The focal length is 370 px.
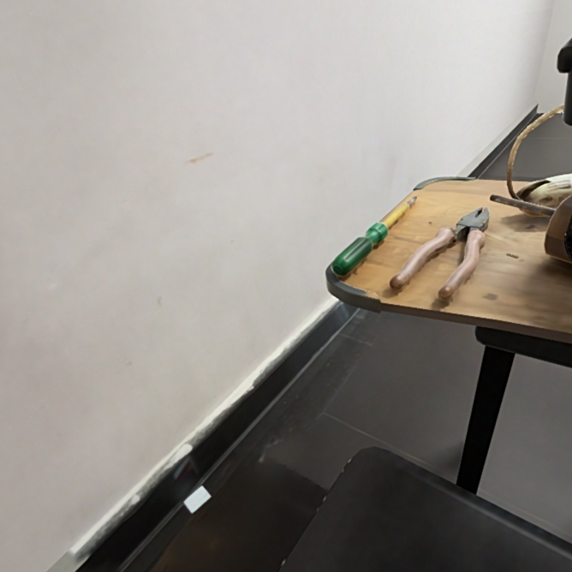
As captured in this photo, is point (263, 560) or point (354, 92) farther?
point (354, 92)

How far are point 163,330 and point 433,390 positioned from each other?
0.641 meters

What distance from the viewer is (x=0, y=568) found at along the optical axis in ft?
1.663

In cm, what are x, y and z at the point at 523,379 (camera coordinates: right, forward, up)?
(56.8, 86.6, -22.6)

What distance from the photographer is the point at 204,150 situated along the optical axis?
0.628 meters

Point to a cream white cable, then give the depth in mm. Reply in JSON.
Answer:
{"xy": [510, 161], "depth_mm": 412}

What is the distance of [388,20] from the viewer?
0.999 meters

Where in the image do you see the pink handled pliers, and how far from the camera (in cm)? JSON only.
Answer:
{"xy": [467, 224], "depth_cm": 43.7}

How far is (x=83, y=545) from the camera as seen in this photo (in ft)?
1.945

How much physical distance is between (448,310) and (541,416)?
0.654 metres

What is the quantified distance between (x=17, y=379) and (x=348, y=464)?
0.446 m

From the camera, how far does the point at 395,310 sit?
0.355 meters

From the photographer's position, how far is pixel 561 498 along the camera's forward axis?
63.6 centimetres

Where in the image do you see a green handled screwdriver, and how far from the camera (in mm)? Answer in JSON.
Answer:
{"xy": [346, 256], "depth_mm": 396}

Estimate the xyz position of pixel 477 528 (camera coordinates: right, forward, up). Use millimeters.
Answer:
(209, 390, -266)

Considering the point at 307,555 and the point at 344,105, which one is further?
the point at 344,105

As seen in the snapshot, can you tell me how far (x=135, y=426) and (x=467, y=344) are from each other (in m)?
0.840

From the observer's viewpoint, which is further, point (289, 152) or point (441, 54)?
point (441, 54)

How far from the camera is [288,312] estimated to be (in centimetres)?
93.5

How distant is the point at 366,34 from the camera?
93.1 centimetres
